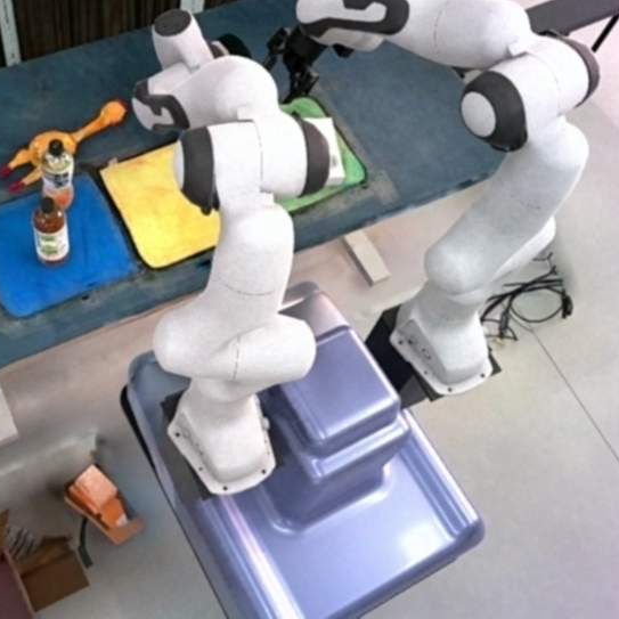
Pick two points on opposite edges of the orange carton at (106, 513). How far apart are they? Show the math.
Physical size ≈ 21.1 cm
Edge pixels: (76, 475), (127, 539)
Size in the image = √((127 - 76)² + (539 - 475)²) = 82 px
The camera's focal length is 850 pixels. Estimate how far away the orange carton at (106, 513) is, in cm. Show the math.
Distance from the camera = focal length · physical size / size in the image = 850 · 21.1 / 82 = 218.7 cm
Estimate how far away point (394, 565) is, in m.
1.88
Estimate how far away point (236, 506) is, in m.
1.91
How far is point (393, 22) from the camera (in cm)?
134.1
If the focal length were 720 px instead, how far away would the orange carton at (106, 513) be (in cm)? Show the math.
Distance from the camera = focal length · physical size / size in the image = 720 · 21.1 / 82 = 185.3 cm
